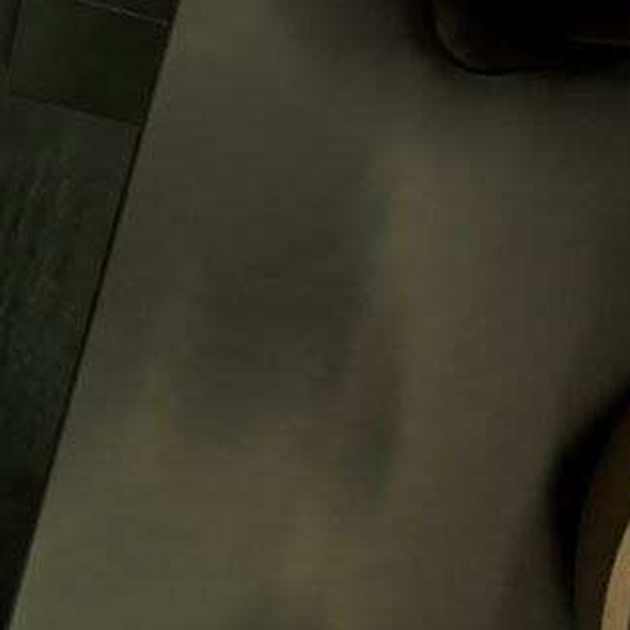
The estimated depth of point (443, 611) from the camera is 0.209 m.
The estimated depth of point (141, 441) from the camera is 0.196 m.
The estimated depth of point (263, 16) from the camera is 0.187 m.
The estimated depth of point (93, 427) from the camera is 0.195 m.
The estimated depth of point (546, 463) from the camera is 0.207 m.
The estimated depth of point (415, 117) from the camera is 0.193 m.
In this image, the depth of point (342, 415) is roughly 0.200 m.
